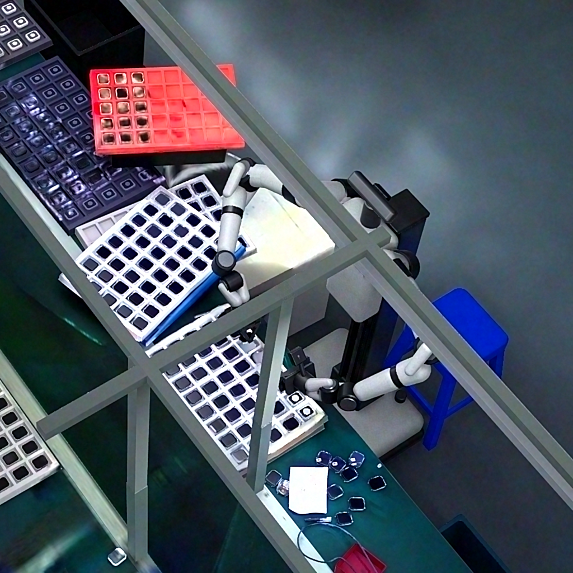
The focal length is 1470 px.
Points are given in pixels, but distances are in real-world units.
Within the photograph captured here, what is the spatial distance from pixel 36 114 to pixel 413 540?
189.3 centimetres

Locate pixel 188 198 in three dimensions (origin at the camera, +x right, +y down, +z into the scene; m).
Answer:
(-0.315, -0.284, 4.735)

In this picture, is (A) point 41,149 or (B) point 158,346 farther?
(A) point 41,149

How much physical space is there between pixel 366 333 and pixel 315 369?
478mm

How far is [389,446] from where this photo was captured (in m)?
4.98

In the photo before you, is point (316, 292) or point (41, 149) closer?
point (41, 149)

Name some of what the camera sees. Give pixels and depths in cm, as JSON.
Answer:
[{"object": "white tray", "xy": [175, 276], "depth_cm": 449.8}]

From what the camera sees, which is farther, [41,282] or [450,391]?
[450,391]

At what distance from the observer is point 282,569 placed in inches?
160.72

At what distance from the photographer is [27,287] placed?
4518mm

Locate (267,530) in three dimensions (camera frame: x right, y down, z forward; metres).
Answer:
(-0.038, 0.501, 3.012)

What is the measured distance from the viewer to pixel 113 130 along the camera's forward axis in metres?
4.68

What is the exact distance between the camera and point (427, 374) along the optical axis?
12.975 feet

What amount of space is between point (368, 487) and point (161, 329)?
784 millimetres

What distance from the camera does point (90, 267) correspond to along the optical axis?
14.711ft

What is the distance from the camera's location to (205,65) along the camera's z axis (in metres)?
3.70

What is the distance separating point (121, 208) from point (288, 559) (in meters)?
1.98

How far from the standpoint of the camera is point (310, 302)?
5.27 m
